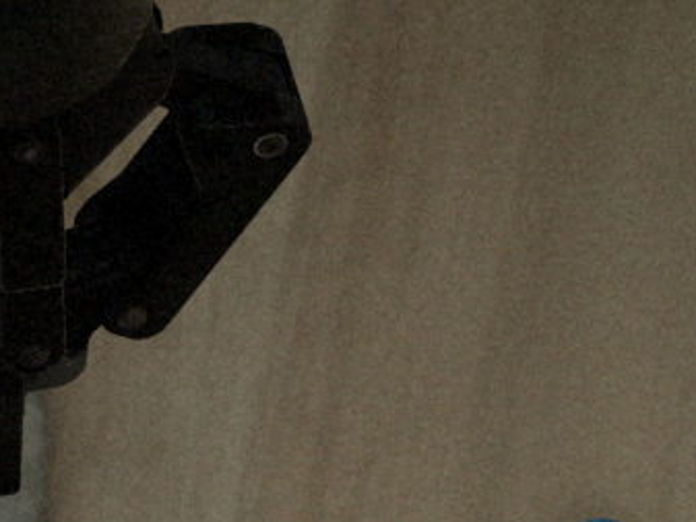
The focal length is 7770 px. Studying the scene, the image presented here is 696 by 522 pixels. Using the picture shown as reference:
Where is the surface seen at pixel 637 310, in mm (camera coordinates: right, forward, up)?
(61, 1651, -11)

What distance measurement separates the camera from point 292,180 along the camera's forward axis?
5.471 feet

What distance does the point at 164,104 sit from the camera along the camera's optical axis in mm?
1407

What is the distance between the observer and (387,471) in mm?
1612

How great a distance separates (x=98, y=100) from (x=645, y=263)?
291 mm

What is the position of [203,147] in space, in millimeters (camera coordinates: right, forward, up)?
(-26, 1407, 21)

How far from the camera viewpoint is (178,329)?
1.634m

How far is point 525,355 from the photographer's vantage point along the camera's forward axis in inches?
64.50

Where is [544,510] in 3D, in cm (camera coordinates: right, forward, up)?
(4.1, 160.8, -5.2)

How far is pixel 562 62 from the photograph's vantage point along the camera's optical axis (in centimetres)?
170.1

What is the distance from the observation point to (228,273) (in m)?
1.647

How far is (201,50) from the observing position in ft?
4.622

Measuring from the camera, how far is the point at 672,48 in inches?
67.21
